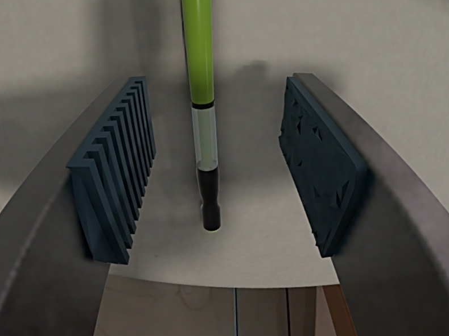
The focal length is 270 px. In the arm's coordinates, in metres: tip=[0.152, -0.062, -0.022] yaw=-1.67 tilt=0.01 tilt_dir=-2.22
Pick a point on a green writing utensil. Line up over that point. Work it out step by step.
Green writing utensil: pixel (201, 107)
Where the gripper would land: (213, 83)
Gap right in the image ≈ -0.004 m
Gap up in the image ≈ -0.007 m
Image right, in the arm's axes = (cos(yaw), sin(yaw)) = (cos(-1.67), sin(-1.67)) = (-0.099, -0.995)
Image up, in the arm's axes = (-sin(yaw), cos(yaw)) = (0.995, -0.099)
Move = gap right × image right + gap up × image up = -0.004 × (-0.099, -0.995) + (-0.007) × (0.995, -0.099) = (-0.007, 0.005) m
Goal = tip + move = (0.152, -0.062) + (-0.007, 0.005) = (0.145, -0.057) m
Length of the move = √((-0.007)² + 0.005²) = 0.009 m
Lined up before moving (within 0.02 m)? 0.009 < 0.02, so yes
